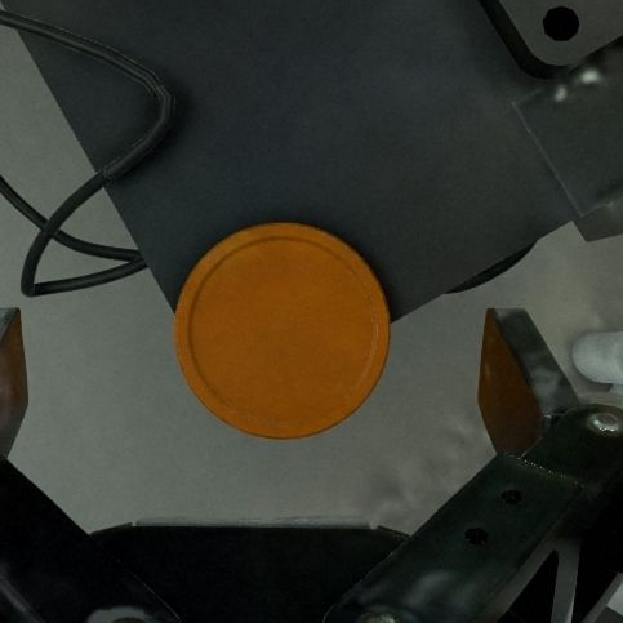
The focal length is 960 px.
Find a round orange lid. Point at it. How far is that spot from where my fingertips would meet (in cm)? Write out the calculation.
Where the fingertips would meet: at (249, 324), depth ≈ 19.4 cm
Round orange lid: at (305, 299), depth ≈ 30.3 cm
Ahead = object depth − fingertip depth = 30.3 − 19.4 = 10.9 cm
Right of the fingertips ≈ 1.8 cm
Down from the fingertips ≈ 0.1 cm
Straight-line distance = √(ahead² + right² + down²) = √(10.9² + 1.8² + 0.1²) = 11.0 cm
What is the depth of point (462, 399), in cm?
113.8
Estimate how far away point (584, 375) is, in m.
1.133
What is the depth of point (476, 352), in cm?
114.2
